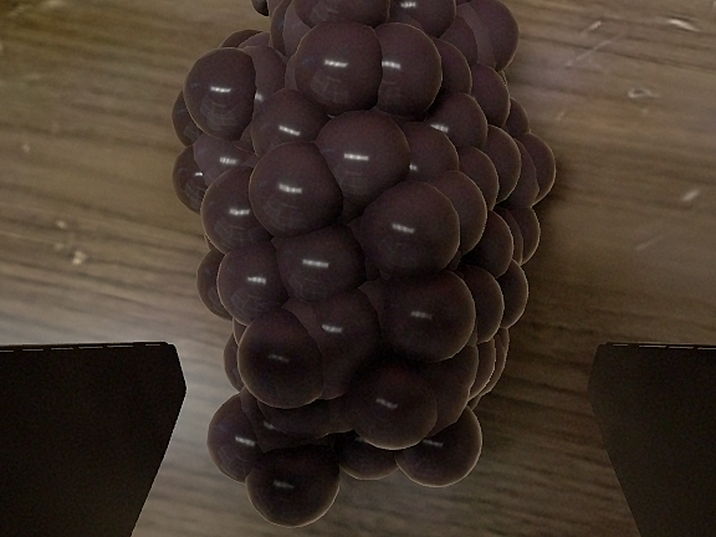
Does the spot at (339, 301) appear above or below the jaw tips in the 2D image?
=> Above
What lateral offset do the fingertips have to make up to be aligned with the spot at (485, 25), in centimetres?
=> Right 2.3 centimetres
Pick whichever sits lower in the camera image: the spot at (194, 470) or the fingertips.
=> The spot at (194, 470)
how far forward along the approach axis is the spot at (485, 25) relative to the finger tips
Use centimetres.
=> 7.3 centimetres
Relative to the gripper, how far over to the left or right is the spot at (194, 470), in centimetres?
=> Left 5.0 centimetres
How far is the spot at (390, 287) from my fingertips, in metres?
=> 0.018 metres
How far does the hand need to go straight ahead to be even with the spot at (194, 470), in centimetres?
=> 2.1 centimetres
